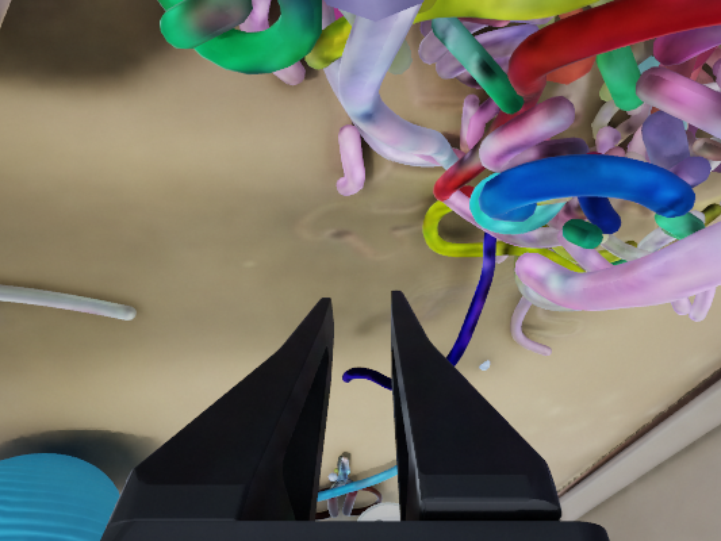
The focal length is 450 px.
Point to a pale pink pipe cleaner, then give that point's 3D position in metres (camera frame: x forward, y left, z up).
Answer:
(518, 311), at (0.241, -0.087, -0.023)

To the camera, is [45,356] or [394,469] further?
[394,469]

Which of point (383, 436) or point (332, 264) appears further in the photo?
point (383, 436)

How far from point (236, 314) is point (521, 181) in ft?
0.606

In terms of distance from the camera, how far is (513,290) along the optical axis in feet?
0.809

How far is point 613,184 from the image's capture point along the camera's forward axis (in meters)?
0.067

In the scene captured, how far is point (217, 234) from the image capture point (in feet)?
0.634

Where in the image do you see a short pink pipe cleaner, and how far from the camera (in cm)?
(352,157), 16.2 cm

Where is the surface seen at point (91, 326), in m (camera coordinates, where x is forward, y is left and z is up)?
(0.221, 0.127, -0.027)

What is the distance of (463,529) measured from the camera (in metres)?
0.060

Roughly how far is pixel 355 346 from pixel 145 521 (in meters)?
0.200

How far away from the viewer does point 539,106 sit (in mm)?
79

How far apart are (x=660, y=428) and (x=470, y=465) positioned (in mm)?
446

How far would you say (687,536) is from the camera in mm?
445

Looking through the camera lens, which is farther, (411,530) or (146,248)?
(146,248)

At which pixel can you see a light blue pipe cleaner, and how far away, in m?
[364,482], 0.375 m

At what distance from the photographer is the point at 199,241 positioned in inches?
7.66

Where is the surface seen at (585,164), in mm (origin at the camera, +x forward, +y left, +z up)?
(67, -34, 16)

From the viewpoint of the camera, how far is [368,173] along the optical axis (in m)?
0.182

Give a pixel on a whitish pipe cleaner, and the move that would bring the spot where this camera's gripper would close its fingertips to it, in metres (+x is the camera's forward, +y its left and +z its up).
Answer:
[42,299], offset (0.059, 0.135, -0.001)

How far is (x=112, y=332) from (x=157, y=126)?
0.115 metres
